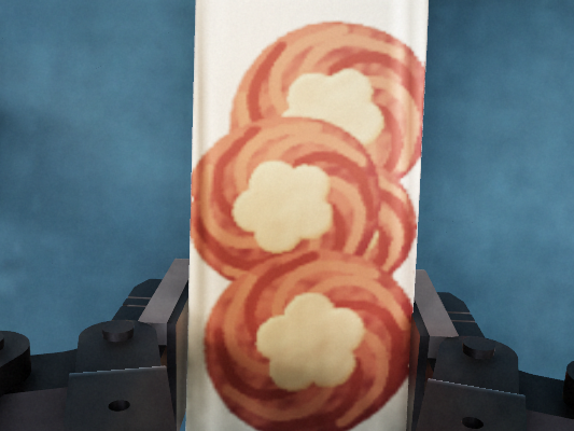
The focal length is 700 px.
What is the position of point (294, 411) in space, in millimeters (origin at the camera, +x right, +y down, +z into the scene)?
(1, 35, 127)

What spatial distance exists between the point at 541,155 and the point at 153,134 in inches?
4.03

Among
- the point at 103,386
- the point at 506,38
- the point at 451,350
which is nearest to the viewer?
the point at 103,386

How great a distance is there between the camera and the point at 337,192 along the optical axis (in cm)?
12.5

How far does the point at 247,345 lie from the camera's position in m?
0.127

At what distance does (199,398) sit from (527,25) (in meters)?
0.127

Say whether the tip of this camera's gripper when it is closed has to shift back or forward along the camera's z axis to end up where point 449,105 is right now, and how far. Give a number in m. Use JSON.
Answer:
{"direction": "forward", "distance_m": 0.033}

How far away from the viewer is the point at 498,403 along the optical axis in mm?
85

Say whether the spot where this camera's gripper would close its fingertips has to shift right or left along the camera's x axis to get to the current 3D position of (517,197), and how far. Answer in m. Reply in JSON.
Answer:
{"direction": "right", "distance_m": 0.058}

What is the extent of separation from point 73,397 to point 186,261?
67mm

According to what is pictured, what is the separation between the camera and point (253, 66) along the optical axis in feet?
0.411

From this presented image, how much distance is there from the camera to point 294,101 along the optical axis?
0.125 metres

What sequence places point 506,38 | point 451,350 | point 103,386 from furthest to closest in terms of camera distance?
point 506,38 → point 451,350 → point 103,386

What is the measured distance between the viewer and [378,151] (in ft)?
0.411

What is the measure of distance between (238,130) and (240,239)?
0.064 feet

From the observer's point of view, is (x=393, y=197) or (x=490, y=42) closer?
(x=393, y=197)

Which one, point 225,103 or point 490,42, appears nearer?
point 225,103

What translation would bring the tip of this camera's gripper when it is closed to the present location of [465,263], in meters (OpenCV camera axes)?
(0.045, -0.009, 0.034)

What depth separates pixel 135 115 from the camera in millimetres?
187

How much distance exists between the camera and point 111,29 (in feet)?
0.611

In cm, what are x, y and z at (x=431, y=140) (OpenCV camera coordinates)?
(3.8, -2.0, 18.4)

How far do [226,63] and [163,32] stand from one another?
6.8cm

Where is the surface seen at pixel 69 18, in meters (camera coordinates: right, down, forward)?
(-0.058, -0.052, 0.186)

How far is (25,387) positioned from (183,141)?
0.095 metres

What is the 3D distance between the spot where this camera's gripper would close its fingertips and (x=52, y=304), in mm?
76

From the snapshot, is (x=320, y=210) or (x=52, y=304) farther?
(x=52, y=304)

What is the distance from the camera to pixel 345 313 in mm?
126
